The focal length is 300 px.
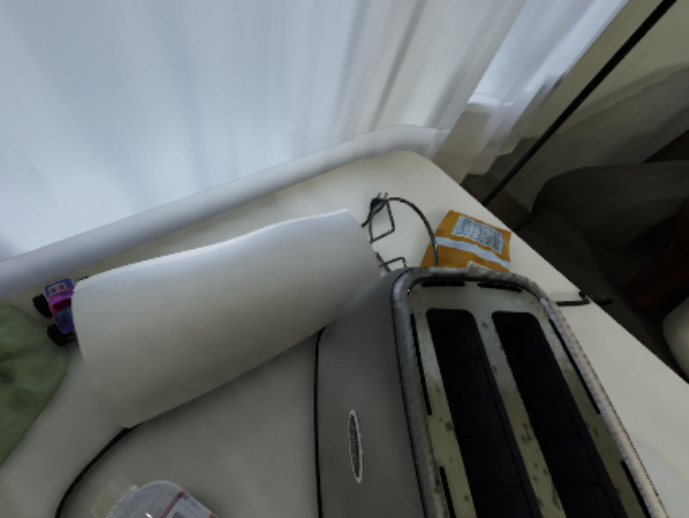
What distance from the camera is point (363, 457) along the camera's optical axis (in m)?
0.20

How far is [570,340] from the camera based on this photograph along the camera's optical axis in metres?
0.23

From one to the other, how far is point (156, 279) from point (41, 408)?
18.5cm

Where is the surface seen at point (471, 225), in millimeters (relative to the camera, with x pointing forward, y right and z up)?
(483, 186, 53)

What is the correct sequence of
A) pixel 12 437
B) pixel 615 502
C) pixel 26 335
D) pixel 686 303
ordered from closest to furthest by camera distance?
pixel 615 502 → pixel 12 437 → pixel 26 335 → pixel 686 303

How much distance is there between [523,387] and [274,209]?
362 mm

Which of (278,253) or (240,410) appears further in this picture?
(240,410)

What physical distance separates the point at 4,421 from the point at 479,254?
1.856 ft

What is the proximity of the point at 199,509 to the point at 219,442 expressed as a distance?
0.06 metres

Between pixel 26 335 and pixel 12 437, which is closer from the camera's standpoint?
pixel 12 437

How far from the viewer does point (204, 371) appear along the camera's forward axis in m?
0.26

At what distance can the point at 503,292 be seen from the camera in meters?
0.24

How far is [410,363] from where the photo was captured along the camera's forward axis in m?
0.19

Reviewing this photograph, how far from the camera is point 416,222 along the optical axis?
1.679ft

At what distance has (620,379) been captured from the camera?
17.88 inches

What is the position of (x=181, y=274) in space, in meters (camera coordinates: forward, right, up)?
(0.246, -0.145, -0.013)

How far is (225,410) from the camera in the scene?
306mm
